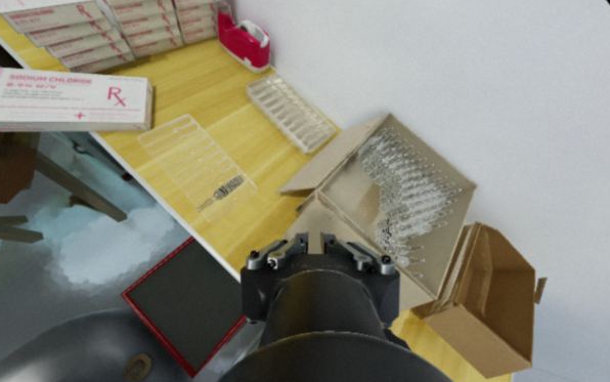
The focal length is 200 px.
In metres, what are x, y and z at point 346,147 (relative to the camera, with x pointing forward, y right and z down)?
(0.355, 0.074, -0.079)

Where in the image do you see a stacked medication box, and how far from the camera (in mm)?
(50, 36), 285 mm

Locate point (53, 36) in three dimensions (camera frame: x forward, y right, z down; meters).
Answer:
(0.287, -0.380, -0.234)

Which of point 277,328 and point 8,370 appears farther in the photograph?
point 8,370

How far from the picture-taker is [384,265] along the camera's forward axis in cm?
11.2

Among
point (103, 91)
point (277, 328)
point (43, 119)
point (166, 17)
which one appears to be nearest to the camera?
point (277, 328)

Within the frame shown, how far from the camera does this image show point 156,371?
598 millimetres

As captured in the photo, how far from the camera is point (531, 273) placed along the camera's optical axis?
0.355 m

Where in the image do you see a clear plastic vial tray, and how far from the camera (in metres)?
[193, 165], 0.359 metres

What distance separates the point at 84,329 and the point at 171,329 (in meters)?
0.230

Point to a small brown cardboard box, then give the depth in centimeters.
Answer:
(472, 307), 39.4 centimeters

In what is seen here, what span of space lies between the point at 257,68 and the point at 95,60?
301 mm

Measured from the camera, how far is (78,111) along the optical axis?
31.4 centimetres

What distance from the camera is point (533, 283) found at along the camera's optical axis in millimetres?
343

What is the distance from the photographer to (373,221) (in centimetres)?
42.0

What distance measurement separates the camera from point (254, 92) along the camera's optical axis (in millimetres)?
427

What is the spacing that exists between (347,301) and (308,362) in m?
0.038

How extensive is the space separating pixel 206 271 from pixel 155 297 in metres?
0.165

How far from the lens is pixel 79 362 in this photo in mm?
550
